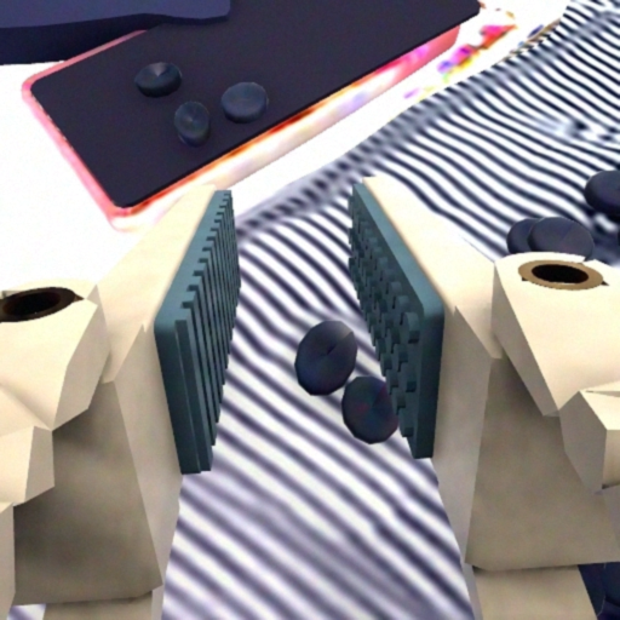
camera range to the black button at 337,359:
12 centimeters.
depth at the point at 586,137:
17 centimeters.
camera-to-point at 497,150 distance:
16 centimeters.
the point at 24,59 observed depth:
19 centimeters.
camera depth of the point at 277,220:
15 centimeters.
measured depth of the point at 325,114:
17 centimeters.
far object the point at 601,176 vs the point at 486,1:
The point at 486,1.
